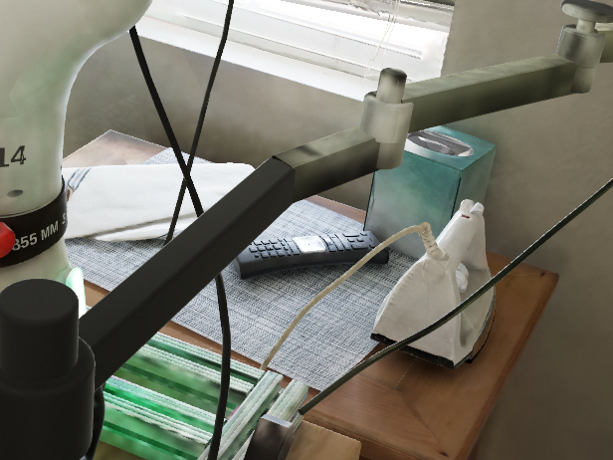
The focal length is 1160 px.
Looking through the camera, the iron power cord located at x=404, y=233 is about 3.8 feet away.
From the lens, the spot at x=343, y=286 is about 4.4 feet away.
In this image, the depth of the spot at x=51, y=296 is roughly 1.5 feet.
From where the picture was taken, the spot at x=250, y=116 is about 5.3 feet away.
